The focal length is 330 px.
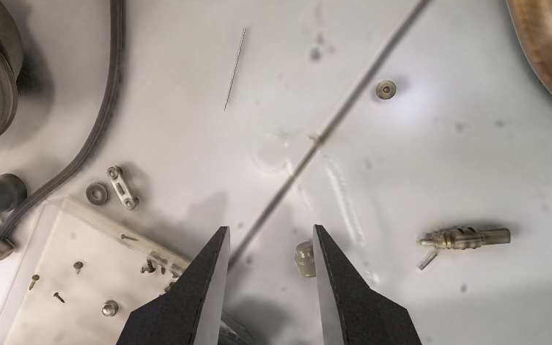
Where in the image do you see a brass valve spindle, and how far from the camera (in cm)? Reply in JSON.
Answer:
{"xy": [450, 242], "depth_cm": 13.8}

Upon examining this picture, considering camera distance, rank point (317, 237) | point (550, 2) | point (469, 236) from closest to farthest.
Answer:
point (317, 237), point (550, 2), point (469, 236)

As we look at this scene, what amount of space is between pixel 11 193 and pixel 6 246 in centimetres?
3.0

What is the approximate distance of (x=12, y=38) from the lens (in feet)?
0.450

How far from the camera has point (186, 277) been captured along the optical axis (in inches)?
2.53

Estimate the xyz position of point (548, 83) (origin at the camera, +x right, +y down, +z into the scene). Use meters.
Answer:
(0.106, -0.034, 0.127)

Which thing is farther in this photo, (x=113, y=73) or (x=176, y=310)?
(x=113, y=73)

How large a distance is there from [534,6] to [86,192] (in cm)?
20.4

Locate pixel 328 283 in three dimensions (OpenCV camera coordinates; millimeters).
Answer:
(10, 22, 65)

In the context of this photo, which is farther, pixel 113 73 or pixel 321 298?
pixel 113 73

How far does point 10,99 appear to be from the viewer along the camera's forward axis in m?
0.129

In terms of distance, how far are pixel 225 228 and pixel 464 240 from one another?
0.350 ft

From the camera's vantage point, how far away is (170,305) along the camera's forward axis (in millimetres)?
56

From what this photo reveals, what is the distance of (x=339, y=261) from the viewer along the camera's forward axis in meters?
0.070

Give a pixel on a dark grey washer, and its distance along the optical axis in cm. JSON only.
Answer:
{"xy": [97, 202], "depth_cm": 16.3}

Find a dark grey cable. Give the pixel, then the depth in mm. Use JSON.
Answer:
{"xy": [108, 106], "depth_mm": 151}

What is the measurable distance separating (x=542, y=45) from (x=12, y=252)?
25.9cm

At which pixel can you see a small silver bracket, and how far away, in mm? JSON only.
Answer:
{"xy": [116, 182], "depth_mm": 158}

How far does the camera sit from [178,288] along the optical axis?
0.061m

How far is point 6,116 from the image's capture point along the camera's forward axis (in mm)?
132

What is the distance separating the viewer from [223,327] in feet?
0.501
